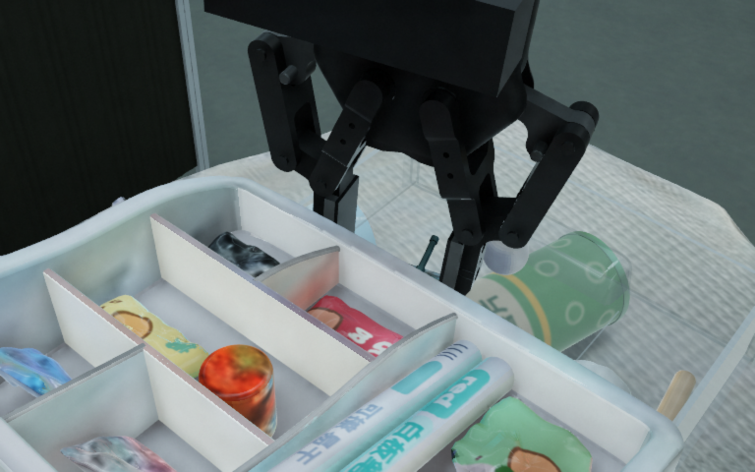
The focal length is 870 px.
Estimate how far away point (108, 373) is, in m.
0.27
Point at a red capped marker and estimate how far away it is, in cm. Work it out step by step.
Location: (429, 432)
Edge pixels: (418, 410), (445, 446)
Apparent span = √((445 - 418)² + (446 - 410)²) = 45 px
Actual span ≈ 1.5 cm
Distance from the camera = focal length · actual span / apparent span = 870 · 1.5 / 45 = 29.0 cm
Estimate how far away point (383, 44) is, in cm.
23.7
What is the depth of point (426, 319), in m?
0.34
